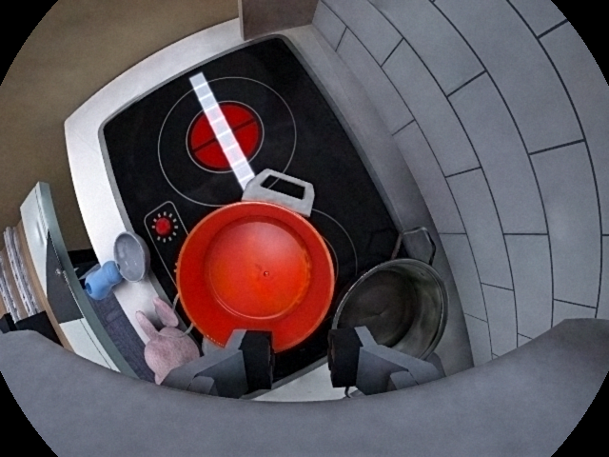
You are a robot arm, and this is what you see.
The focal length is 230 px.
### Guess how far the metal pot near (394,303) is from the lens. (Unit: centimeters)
17.3

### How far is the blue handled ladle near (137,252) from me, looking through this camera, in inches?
5.5

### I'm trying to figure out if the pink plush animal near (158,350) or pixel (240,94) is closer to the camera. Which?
pink plush animal near (158,350)

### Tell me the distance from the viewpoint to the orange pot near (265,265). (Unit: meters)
0.154

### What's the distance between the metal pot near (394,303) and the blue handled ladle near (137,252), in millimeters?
204

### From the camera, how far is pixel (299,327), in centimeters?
12.9

